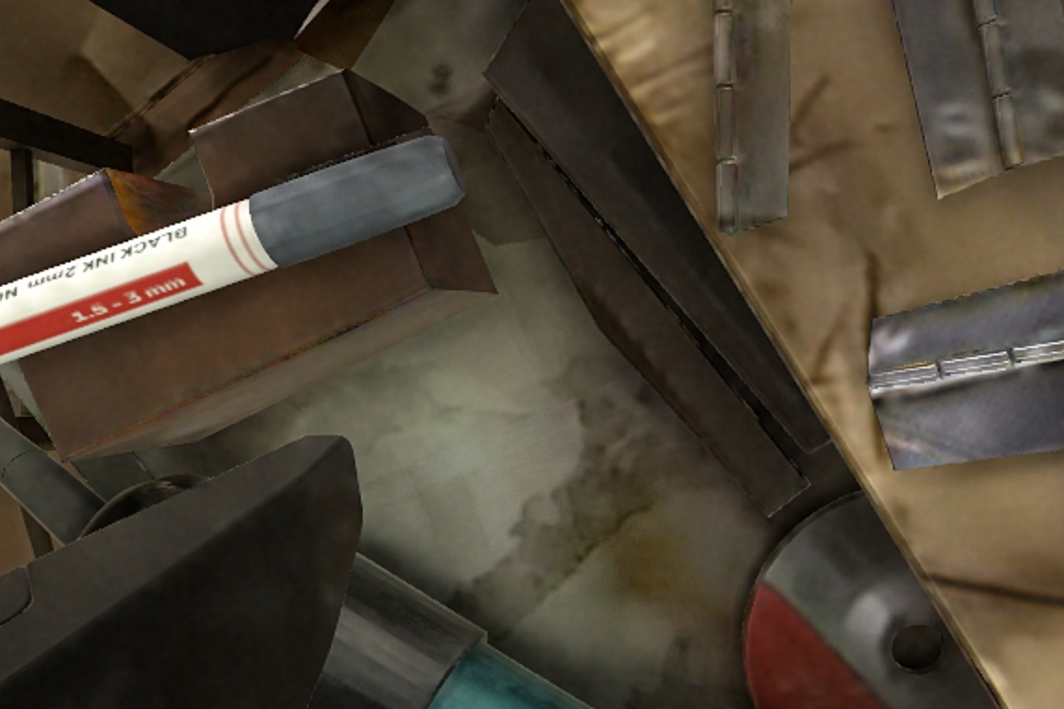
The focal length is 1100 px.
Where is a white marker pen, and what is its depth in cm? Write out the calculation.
Pixel: (147, 281)
Opposite edges: (93, 253), (117, 323)
Span in the image = √((117 - 93)² + (323 - 253)²) = 74 px
Physical span ≈ 1.7 cm
Depth = focal length × physical span / span in the image = 1100 × 1.7 / 74 = 25.3 cm
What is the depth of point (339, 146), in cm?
25.8
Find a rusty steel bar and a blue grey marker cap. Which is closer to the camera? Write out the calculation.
Rusty steel bar: pixel (692, 378), depth ≈ 31.3 cm
Blue grey marker cap: pixel (391, 168), depth ≈ 24.4 cm
Comparison: 24.4 < 31.3
Closer to the camera: blue grey marker cap
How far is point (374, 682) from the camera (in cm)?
27.7
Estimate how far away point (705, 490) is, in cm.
33.2
